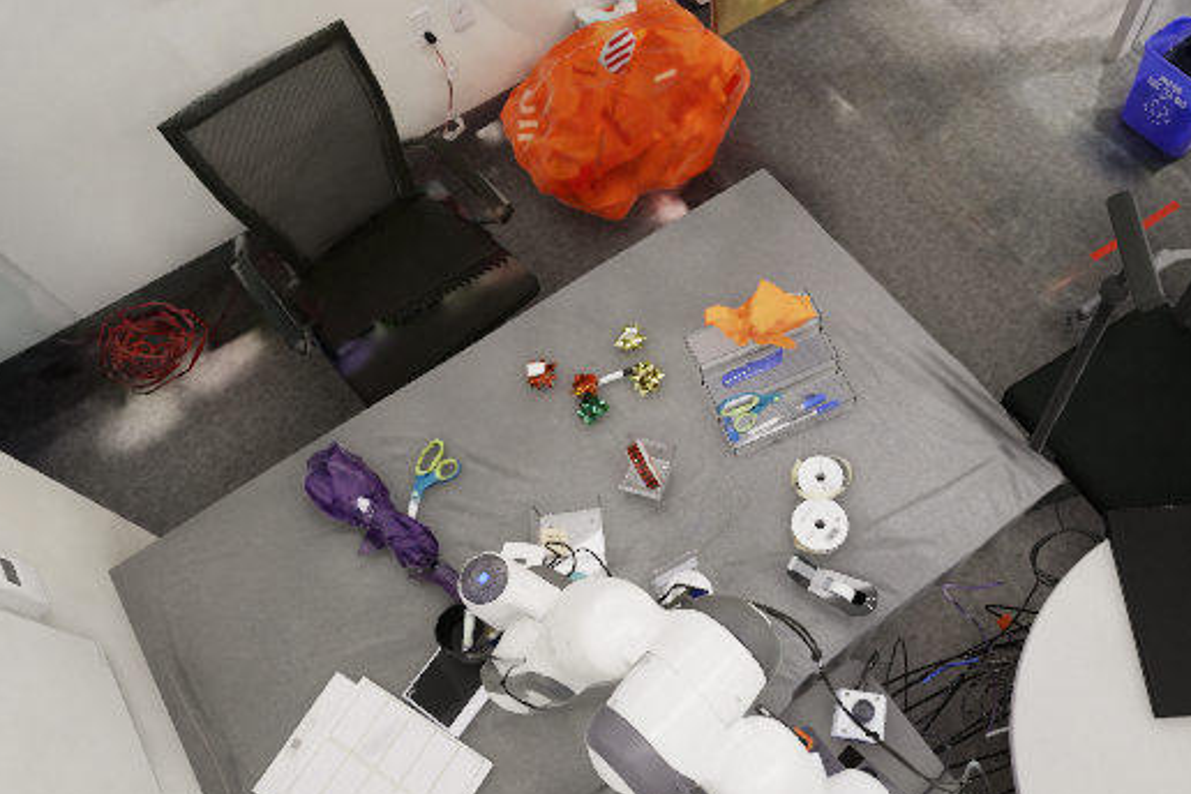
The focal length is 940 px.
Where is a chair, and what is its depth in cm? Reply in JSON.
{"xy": [317, 192], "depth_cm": 222.7}
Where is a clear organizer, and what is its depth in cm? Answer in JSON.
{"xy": [716, 347], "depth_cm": 177.7}
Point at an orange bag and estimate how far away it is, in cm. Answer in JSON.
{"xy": [626, 77], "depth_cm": 272.1}
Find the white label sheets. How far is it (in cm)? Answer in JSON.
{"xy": [372, 767], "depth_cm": 154.5}
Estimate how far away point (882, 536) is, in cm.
168.2
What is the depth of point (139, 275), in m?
2.733
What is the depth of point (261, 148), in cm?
206.8
